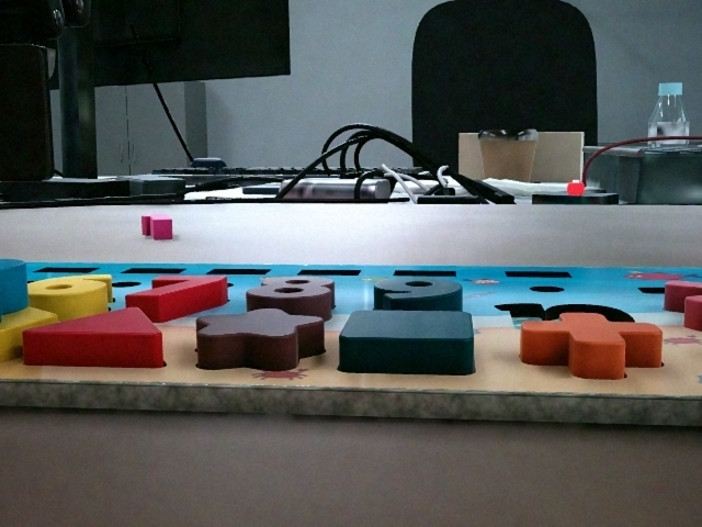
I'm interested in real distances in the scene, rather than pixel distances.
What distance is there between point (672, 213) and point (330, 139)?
1.292 ft

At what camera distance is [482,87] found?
2.086 metres

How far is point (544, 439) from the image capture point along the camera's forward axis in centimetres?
17.4

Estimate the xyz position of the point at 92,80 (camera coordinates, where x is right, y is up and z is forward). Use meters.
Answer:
(-0.313, 0.221, 1.020)

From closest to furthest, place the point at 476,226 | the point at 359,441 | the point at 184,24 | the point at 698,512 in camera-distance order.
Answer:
the point at 698,512
the point at 359,441
the point at 476,226
the point at 184,24

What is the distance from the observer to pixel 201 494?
149mm

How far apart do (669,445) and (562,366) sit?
1.44 inches

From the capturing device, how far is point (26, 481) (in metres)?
0.156

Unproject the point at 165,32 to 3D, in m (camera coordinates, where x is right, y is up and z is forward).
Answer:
(-0.225, 0.279, 1.020)

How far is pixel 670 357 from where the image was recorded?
0.209 meters

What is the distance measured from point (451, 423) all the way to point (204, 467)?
0.182 ft

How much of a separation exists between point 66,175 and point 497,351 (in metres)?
0.916

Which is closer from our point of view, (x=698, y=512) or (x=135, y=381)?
(x=698, y=512)

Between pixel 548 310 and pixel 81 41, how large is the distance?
871 millimetres

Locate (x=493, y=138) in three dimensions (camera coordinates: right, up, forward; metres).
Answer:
(0.185, 0.162, 1.096)

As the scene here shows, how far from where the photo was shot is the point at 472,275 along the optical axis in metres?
0.335

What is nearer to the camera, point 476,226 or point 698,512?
point 698,512

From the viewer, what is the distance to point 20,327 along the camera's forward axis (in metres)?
0.215

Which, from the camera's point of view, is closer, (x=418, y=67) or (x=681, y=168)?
(x=681, y=168)

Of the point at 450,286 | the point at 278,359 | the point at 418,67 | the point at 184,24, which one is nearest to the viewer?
the point at 278,359

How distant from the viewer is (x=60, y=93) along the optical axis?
1.023m

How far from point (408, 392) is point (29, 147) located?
0.135 metres

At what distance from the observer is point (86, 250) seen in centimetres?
47.4
